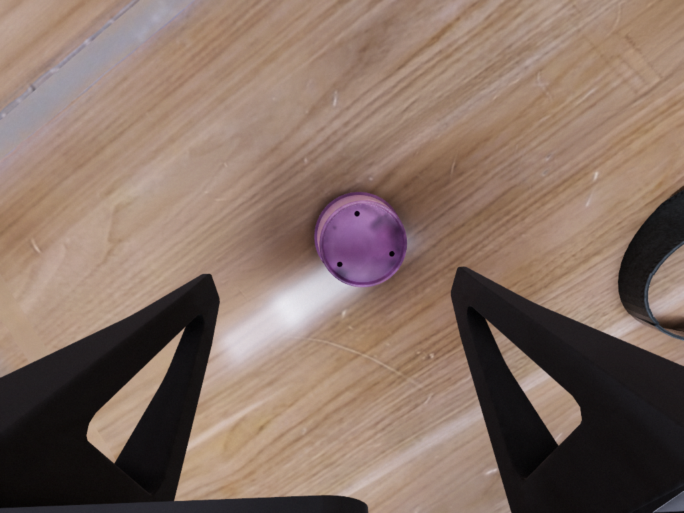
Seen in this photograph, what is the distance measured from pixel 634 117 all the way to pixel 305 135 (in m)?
0.217

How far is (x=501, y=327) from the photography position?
0.281 ft

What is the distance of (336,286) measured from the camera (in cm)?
22.0

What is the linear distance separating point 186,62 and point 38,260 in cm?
16.8

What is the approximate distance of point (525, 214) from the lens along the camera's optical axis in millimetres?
214

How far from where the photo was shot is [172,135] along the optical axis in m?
0.201

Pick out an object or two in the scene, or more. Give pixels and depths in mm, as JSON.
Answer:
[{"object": "black belt", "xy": [649, 237], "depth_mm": 209}, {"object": "purple round container", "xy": [378, 239], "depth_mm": 176}]

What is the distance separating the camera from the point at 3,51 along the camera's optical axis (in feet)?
0.624

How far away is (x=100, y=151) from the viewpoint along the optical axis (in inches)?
7.93

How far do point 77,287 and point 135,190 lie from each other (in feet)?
0.270

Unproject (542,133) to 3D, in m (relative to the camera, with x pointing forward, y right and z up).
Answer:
(0.204, 0.132, 0.081)

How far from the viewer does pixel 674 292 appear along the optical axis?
8.89 inches

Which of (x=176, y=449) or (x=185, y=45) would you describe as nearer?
(x=176, y=449)

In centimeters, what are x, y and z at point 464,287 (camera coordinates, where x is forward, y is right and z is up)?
(10.7, 4.2, -1.1)

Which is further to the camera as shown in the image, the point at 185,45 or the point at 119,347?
the point at 185,45

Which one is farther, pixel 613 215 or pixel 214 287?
pixel 613 215

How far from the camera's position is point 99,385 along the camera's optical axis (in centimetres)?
6.1

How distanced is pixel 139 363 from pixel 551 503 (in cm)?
10.0
